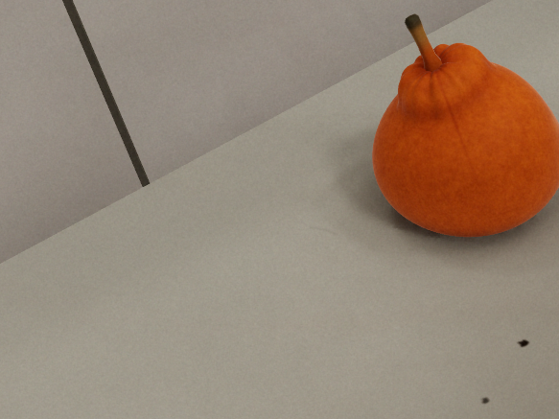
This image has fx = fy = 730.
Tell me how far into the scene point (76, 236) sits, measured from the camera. I'd say 0.410 meters.
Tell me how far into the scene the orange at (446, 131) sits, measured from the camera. I'd say 0.303 meters.
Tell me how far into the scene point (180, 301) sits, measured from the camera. I'd say 0.349 meters.
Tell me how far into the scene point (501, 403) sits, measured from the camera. I'd say 0.273 meters.
